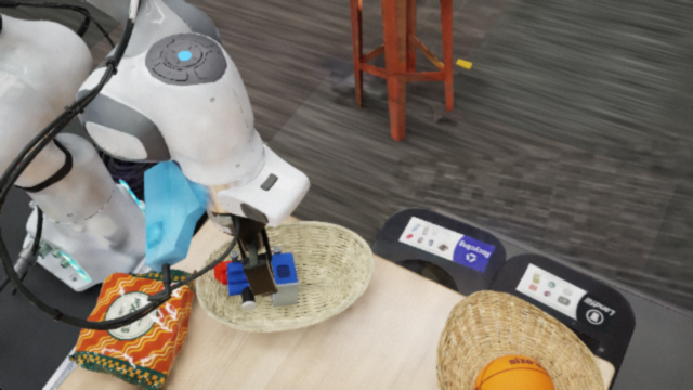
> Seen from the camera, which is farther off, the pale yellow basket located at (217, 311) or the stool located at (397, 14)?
the stool
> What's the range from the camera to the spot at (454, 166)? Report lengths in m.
2.31 m
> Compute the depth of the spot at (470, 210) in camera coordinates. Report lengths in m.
2.18 m
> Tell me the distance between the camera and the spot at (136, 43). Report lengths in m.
0.64 m
